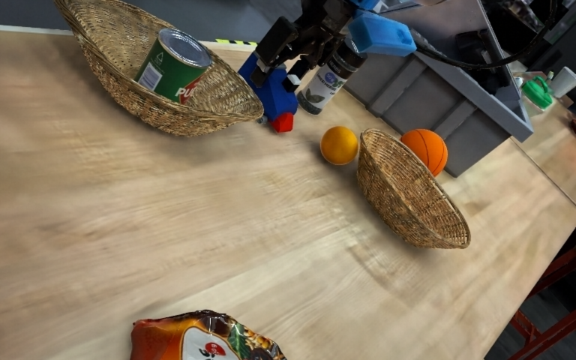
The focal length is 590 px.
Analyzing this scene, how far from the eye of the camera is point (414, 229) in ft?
2.651

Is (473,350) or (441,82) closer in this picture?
(473,350)

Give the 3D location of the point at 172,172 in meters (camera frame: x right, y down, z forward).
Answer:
(-0.123, -0.008, 0.633)

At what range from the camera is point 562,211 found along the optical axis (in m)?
1.465

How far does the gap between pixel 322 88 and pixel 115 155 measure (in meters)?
0.412

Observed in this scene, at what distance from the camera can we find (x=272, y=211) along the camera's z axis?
2.288 feet

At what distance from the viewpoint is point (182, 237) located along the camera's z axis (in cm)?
57.4

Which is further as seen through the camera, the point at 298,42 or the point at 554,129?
the point at 554,129

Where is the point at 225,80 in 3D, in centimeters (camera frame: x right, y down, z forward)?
(-7.9, -12.5, 74.5)

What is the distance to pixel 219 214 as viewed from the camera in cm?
63.2

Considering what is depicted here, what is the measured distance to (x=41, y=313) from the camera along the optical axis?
0.430 metres

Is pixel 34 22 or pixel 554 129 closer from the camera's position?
pixel 554 129

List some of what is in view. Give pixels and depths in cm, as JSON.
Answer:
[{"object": "brown basket", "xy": [394, 202], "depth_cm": 80.8}, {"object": "orange fruit", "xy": [337, 153], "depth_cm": 84.1}]

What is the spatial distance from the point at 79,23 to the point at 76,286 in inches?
11.06

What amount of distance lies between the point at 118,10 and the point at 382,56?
0.513 meters

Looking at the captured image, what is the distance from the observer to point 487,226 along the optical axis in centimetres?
108.7

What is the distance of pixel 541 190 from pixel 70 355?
131.8cm

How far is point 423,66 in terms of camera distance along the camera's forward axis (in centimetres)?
103.6
